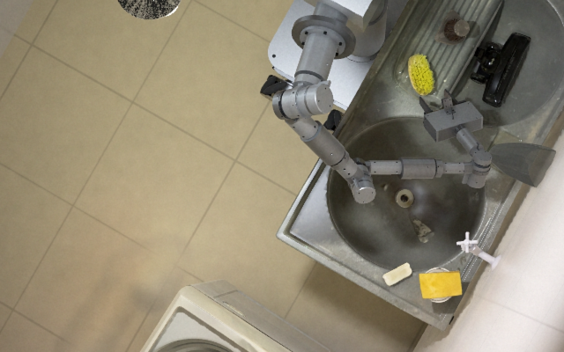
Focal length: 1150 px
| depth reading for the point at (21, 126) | 4.4m |
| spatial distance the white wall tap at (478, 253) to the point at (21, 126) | 2.0m |
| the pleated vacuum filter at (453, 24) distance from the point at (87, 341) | 1.8m |
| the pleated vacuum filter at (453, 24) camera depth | 3.5m |
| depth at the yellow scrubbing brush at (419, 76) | 3.5m |
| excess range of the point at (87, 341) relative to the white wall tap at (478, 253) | 1.1m |
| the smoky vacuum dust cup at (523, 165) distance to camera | 3.2m |
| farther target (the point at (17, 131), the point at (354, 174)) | the point at (17, 131) |
